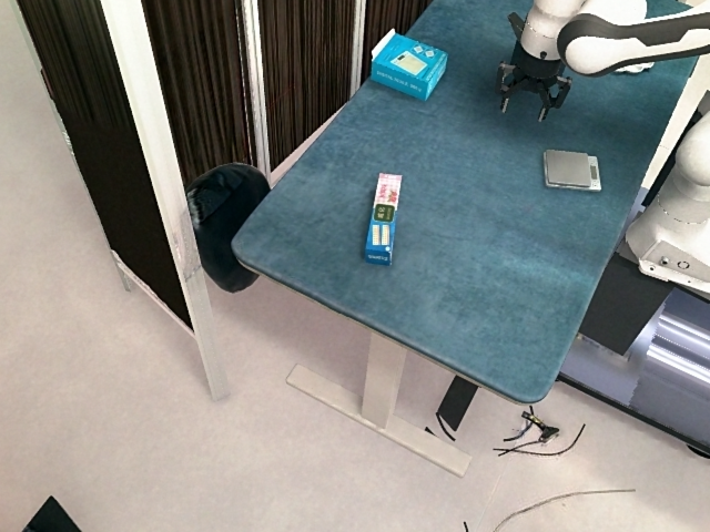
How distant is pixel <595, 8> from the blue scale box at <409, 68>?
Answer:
Around 2.4 feet, point to point.
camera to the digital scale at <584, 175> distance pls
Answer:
It's about 5.4 feet away.
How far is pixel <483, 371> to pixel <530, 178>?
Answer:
They're about 1.7 feet apart.
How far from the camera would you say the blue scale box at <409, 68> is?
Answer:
Looks like 5.8 feet.
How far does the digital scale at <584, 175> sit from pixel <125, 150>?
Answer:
3.3 feet or so.
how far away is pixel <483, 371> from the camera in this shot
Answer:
Close to 4.5 feet.
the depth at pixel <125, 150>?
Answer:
Roughly 4.7 feet.
